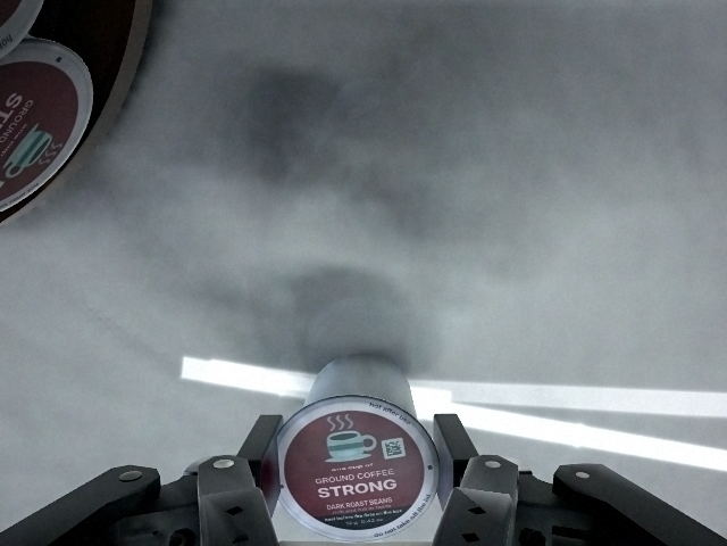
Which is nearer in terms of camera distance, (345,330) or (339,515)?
(339,515)

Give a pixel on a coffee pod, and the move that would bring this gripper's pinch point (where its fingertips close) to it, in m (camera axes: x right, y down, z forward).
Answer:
[332,458], offset (-0.008, -0.001, -0.015)

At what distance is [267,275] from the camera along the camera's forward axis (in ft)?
0.600

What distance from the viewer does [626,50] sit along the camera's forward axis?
0.523ft

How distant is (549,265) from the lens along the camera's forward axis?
0.180 m

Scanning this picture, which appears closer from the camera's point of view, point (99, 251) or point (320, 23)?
point (320, 23)

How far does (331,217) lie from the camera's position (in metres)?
0.176

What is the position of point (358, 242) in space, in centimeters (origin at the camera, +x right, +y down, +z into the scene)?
(-0.2, -1.0, 17.9)

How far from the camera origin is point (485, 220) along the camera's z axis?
0.577ft

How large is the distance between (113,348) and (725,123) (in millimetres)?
212

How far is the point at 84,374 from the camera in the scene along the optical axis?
19.6 cm

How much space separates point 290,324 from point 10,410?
0.110 meters

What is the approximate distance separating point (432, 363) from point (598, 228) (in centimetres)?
7.1

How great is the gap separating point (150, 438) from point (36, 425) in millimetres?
42

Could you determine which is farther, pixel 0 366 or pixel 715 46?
pixel 0 366

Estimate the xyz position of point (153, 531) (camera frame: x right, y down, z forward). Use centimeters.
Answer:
(-4.5, 5.5, 11.7)

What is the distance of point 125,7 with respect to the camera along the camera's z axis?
0.141m

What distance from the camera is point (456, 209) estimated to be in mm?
175
